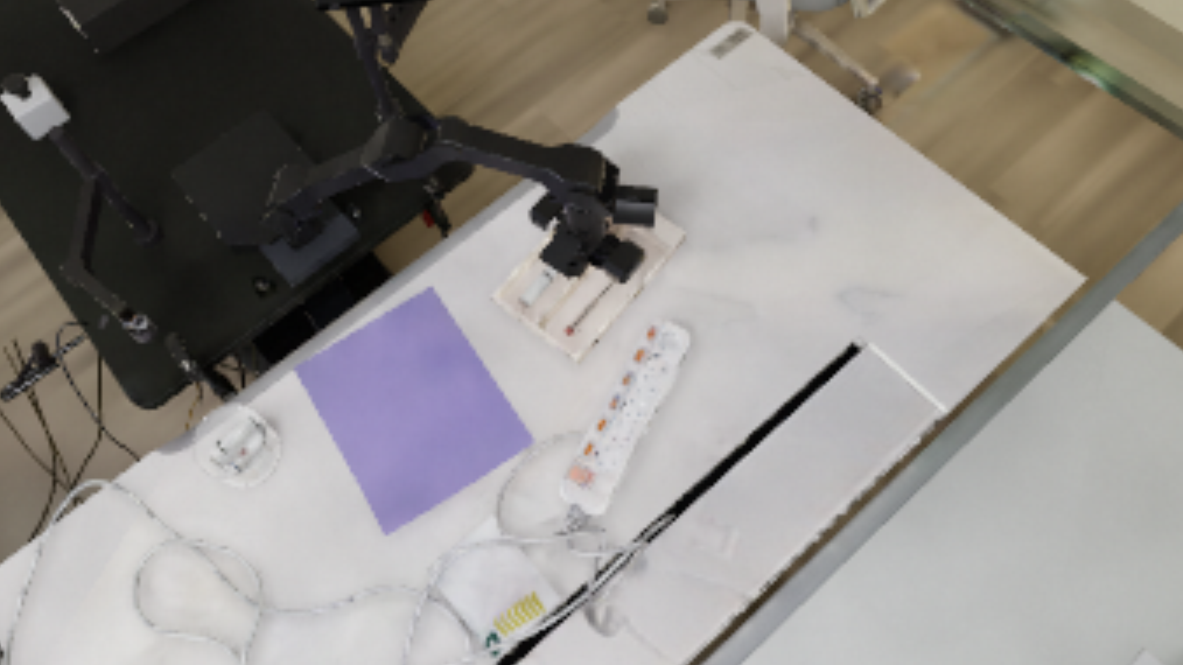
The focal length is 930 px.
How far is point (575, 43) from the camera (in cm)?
269.5
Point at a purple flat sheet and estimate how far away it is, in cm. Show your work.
Pixel: (390, 400)
Edges: (340, 451), (485, 364)
Span in pixels = sqrt((485 - 340)^2 + (451 - 364)^2) = 169 px
Actual span: about 25.9 cm
Distance from the camera = focal length * actual span / span in pixels = 930 * 25.9 / 169 = 142.5 cm
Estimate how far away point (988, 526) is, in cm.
129.2
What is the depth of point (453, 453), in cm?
141.1
